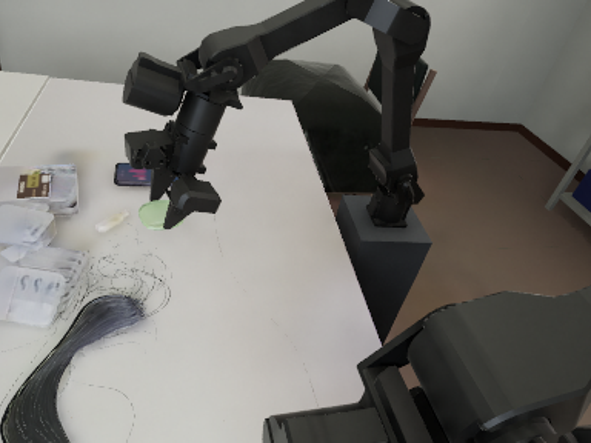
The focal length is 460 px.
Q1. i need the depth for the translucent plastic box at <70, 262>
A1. About 634 millimetres.

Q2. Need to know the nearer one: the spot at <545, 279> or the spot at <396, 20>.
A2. The spot at <396, 20>.

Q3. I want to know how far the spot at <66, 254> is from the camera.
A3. About 644 millimetres.

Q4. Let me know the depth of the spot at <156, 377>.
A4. About 545 millimetres.

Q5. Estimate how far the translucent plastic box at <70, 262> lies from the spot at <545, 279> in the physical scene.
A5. About 2006 millimetres.

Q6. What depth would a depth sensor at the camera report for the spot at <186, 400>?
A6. About 530 millimetres.

